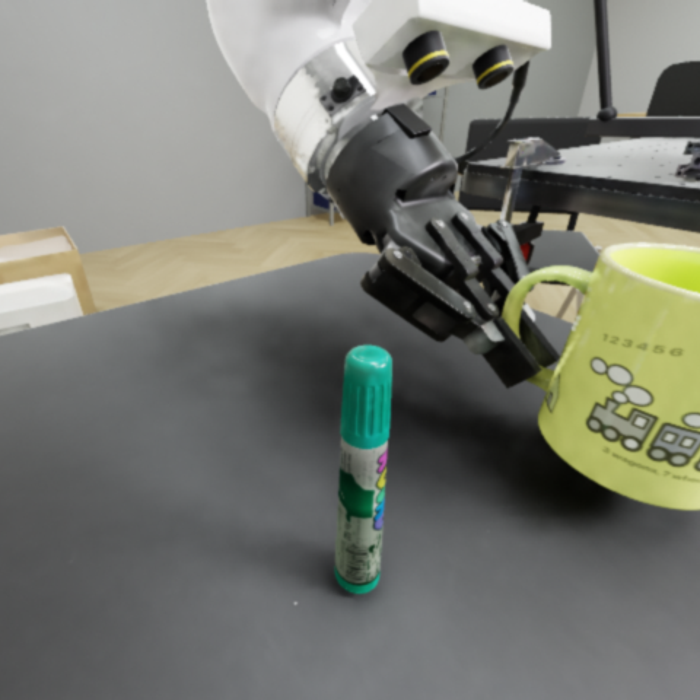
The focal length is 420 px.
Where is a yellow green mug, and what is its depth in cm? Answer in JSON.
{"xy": [683, 368], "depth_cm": 16.1}
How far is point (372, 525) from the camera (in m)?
0.164
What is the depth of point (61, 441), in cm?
28.1
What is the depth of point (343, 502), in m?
0.162
